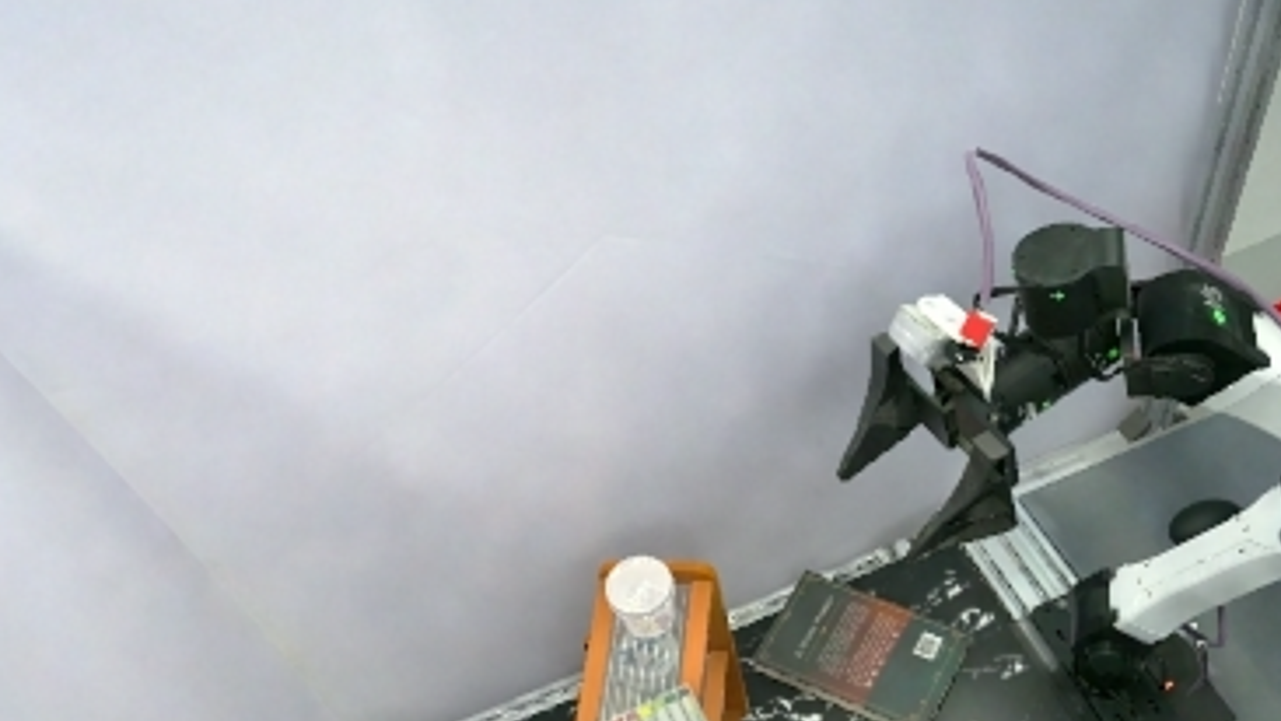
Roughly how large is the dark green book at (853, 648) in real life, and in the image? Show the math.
Real size: about 20.9 cm
Edges: (777, 616), (948, 689)
Size in pixels = sqrt((948 - 777)^2 + (689 - 616)^2) = 186 px
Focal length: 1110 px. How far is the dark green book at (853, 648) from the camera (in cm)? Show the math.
Distance = focal length * real size / size in pixels = 1110 * 20.9 / 186 = 124.7 cm
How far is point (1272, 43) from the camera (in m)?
0.968
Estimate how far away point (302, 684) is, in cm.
120.0
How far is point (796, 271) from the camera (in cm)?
93.1
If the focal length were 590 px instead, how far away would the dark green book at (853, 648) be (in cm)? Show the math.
Distance = focal length * real size / size in pixels = 590 * 20.9 / 186 = 66.3 cm
